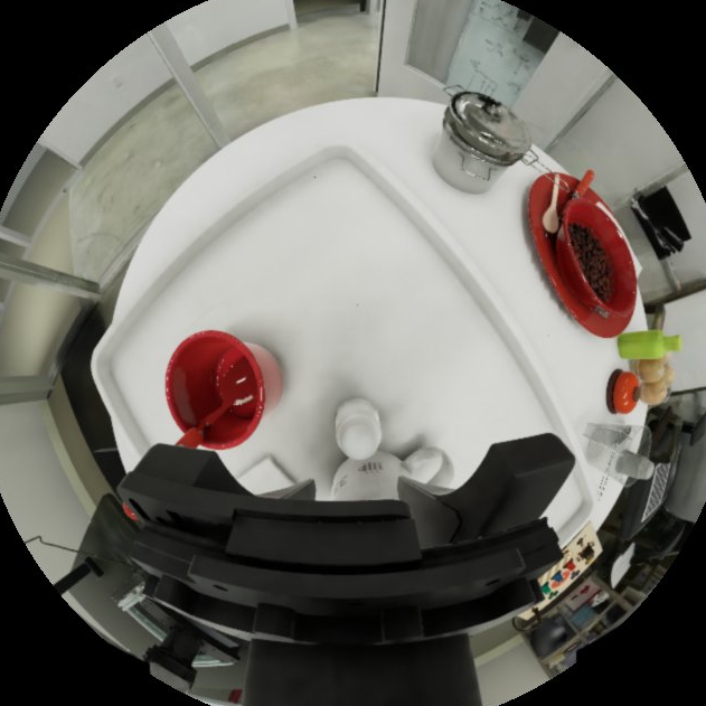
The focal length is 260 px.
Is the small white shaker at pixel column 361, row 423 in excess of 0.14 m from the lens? Yep
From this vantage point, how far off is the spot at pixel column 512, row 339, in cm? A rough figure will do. 24 cm
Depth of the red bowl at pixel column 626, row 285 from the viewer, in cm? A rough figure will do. 22 cm
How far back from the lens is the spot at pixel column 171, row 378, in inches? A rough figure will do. 7 in
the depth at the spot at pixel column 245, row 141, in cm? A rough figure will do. 27 cm
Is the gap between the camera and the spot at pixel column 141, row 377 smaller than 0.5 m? Yep
